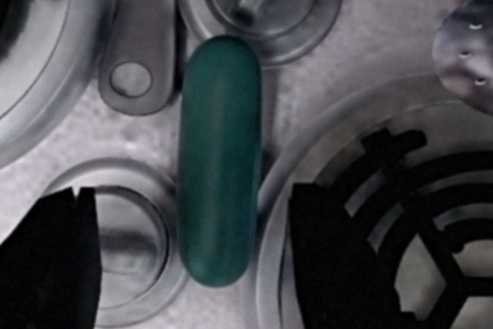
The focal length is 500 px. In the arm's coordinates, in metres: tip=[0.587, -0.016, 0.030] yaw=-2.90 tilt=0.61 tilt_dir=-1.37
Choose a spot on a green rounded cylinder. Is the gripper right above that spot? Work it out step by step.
Green rounded cylinder: at (223, 206)
Where the gripper would land: (193, 202)
Gap right in the picture ≈ 0.008 m
Gap up in the picture ≈ -0.001 m
Picture right, in the arm's axes = (cos(yaw), sin(yaw)) = (cos(-2.90), sin(-2.90)) = (-0.971, -0.239)
Picture up, in the arm's axes = (-sin(yaw), cos(yaw)) = (0.239, -0.971)
Move = gap right × picture right + gap up × picture up = 0.008 × (-0.971, -0.239) + (-0.001) × (0.239, -0.971) = (-0.008, -0.001) m
Target = tip + move = (0.587, -0.016) + (-0.008, -0.001) = (0.579, -0.017) m
Length of the move = √((-0.008)² + (-0.001)²) = 0.008 m
Lined up (within 0.02 m)? 0.008 < 0.02, so yes
